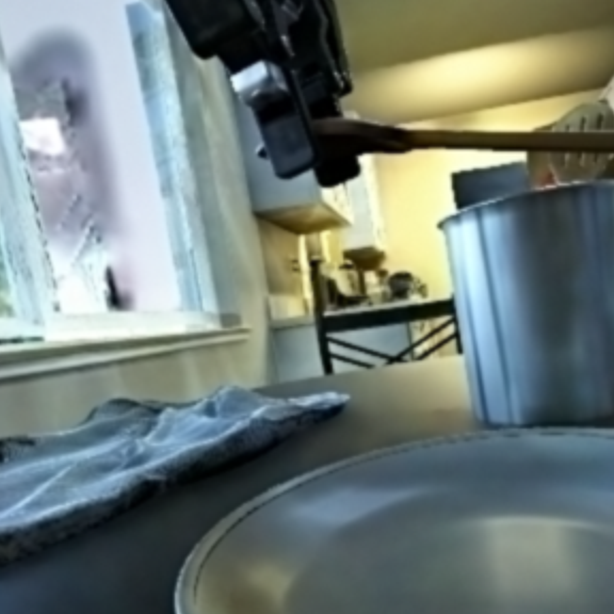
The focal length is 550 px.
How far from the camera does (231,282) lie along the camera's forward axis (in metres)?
2.192

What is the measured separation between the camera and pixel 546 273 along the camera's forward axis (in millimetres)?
357

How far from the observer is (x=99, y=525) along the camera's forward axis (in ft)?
1.022

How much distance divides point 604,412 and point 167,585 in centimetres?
30.1

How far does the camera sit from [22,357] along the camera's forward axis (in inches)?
42.97

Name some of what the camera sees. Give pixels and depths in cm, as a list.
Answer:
- black chair (333, 325): 149.9 cm
- gray plate (608, 602): 13.3 cm
- silver container (534, 314): 36.1 cm
- blue gray cloth (30, 482): 38.4 cm
- wooden spoon (333, 139): 27.0 cm

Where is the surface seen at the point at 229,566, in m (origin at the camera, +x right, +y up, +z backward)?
(-0.025, -0.085, -0.173)

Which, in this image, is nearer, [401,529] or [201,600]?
[201,600]

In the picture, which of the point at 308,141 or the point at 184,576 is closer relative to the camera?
the point at 184,576

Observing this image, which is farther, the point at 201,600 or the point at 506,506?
the point at 506,506

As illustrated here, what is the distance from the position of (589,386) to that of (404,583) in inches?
9.76

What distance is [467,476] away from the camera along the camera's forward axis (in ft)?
0.791

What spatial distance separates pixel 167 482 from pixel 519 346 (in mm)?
255

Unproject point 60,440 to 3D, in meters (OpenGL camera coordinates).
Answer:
(-0.233, -0.133, -0.559)

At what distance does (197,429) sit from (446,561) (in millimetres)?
338

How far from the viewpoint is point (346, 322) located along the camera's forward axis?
1513 mm

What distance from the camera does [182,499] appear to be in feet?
1.104

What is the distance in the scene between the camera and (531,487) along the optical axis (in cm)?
22.3
